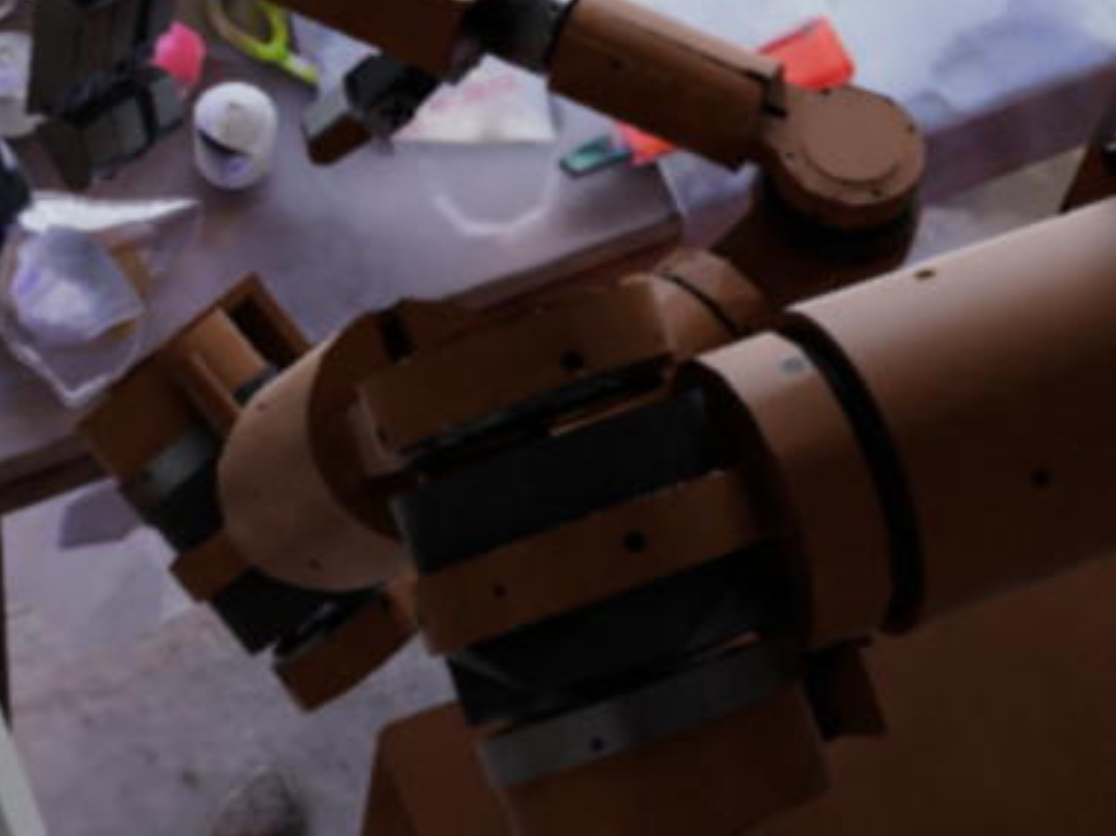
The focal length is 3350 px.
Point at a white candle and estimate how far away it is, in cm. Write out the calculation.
Pixel: (222, 136)
Edge pixels: (235, 82), (235, 187)
Size in the image = 187 − 82 = 105 px
Real size ≈ 5.1 cm
Depth = focal length × real size / size in the image = 3350 × 5.1 / 105 = 162.7 cm
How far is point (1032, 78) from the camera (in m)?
1.652
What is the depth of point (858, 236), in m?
1.400
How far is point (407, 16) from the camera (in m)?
1.406
